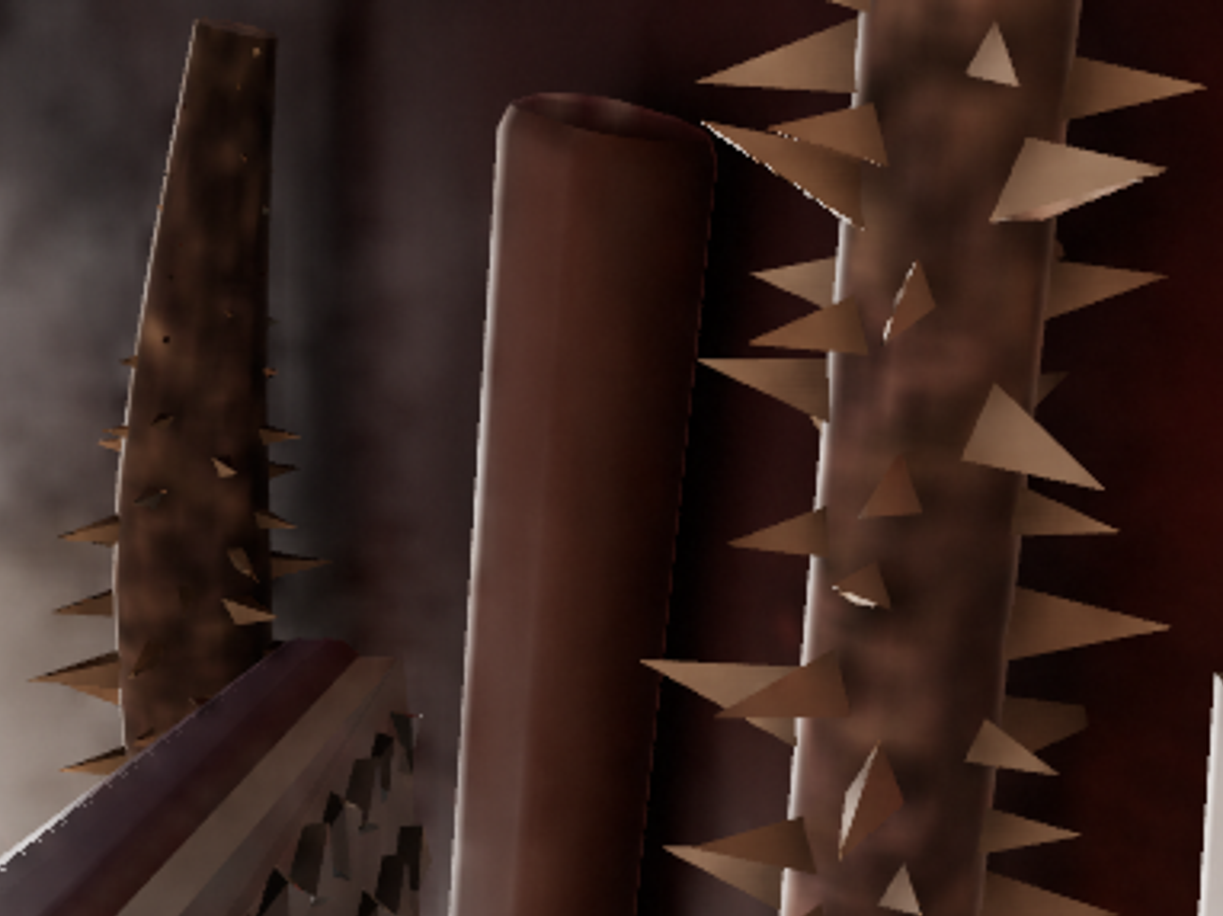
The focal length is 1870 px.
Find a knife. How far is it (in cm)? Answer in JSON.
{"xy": [574, 549], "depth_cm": 13.9}
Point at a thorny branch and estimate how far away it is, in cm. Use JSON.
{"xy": [164, 616], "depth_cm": 17.7}
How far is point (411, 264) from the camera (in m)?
0.168
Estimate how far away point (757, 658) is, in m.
0.143
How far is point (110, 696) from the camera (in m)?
0.189
